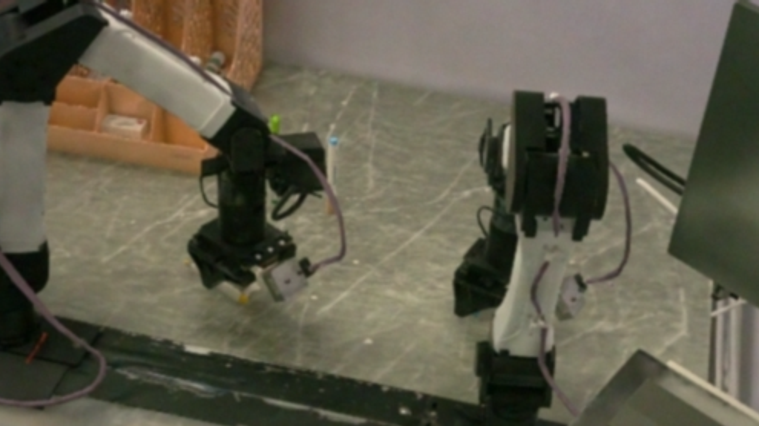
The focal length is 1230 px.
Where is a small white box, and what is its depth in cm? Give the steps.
Location: (124, 124)
Edges: (103, 123), (146, 130)
Span in the image = √((146 - 103)² + (130 - 123)²) = 44 px
Real span ≈ 6.2 cm
Depth = focal length · real span / span in the image = 1230 · 6.2 / 44 = 173.3 cm
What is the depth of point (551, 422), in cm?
145.2
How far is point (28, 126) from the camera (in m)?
1.280
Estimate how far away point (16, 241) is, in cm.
135.6
